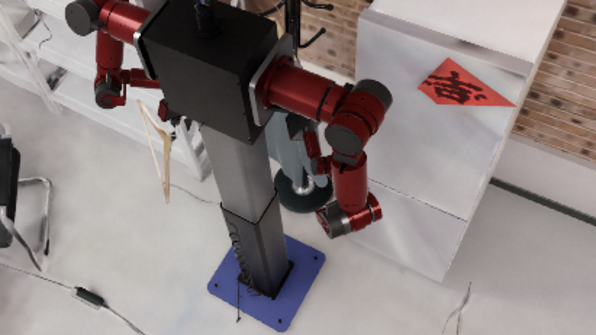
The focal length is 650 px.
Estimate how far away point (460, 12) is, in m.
1.75
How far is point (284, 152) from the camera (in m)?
2.58
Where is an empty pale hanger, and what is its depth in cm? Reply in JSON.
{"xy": [141, 105], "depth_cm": 259.5}
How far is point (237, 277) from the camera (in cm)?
300.4
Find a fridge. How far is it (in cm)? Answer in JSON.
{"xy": [428, 150], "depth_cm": 206.5}
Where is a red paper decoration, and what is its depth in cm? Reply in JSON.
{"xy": [445, 79], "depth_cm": 174.3}
